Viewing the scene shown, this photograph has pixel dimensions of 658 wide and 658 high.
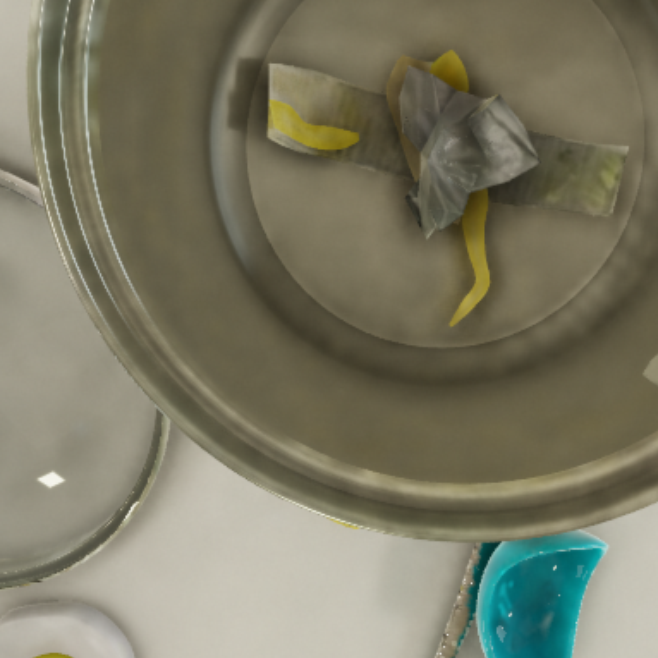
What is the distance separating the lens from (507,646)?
237mm

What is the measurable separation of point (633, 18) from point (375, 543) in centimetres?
21.5

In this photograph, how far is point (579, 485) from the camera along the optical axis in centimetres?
13.5

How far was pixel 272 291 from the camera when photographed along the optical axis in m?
0.219

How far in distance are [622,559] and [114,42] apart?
9.87 inches

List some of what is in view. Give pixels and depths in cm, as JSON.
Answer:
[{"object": "toy fried egg", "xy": [54, 651], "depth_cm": 26.8}, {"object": "crumpled silver wrapper", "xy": [468, 148], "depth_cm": 17.3}]

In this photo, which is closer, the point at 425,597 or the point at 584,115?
the point at 584,115

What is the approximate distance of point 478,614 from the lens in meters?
0.224

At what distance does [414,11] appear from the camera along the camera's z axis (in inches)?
7.72

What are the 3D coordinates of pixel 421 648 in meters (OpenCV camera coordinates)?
(0.041, 0.135, 0.258)

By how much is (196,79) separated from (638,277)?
159mm

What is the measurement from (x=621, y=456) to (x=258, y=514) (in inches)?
6.17

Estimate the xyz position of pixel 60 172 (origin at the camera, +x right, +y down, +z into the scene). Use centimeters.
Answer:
(-5.4, -3.2, 12.9)

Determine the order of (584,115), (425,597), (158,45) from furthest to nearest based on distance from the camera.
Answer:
(425,597) > (584,115) > (158,45)

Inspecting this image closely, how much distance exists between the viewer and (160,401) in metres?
0.135

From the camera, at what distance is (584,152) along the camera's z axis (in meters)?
0.198

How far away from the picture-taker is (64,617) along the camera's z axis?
26.3cm
